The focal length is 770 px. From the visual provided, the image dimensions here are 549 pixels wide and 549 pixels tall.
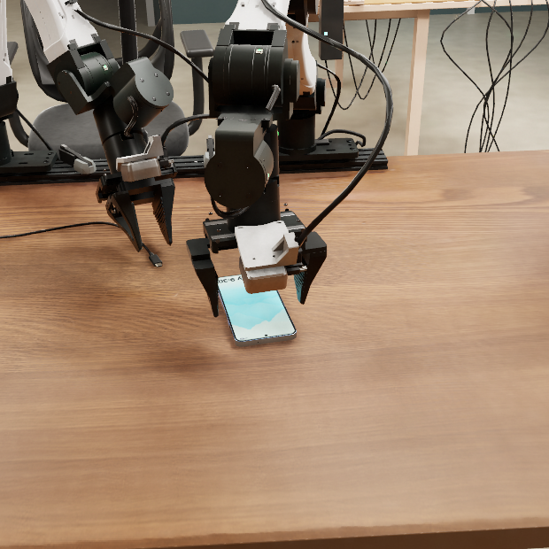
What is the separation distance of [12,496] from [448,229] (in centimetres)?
68.4

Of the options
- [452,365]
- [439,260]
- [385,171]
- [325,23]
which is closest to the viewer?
[452,365]

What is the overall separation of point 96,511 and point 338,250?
1.689 feet

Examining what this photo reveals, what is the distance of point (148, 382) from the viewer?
0.80 metres

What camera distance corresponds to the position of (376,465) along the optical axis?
69.1 centimetres

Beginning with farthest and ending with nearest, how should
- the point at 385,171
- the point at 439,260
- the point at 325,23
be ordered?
the point at 325,23
the point at 385,171
the point at 439,260

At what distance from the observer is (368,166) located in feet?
2.19

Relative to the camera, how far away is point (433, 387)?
786 millimetres

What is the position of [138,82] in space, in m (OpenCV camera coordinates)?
(-0.170, -0.239, 0.960)

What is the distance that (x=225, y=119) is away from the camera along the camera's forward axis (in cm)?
72.5

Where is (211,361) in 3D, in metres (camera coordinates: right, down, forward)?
(-0.068, 0.094, 0.827)

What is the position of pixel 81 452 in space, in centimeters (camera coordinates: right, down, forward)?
(-17.9, 16.4, 70.8)

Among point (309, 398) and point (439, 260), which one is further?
point (439, 260)

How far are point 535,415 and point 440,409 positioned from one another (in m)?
0.09

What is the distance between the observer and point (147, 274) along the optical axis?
99.1 cm

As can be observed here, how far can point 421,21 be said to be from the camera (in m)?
2.54

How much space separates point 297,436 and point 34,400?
26.9 centimetres

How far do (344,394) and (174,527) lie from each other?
0.23 m

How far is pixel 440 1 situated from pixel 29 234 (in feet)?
6.00

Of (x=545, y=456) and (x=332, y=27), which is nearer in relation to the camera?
(x=545, y=456)

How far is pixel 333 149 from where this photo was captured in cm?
126.8

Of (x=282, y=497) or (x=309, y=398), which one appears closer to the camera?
(x=282, y=497)

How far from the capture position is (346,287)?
95.7 cm
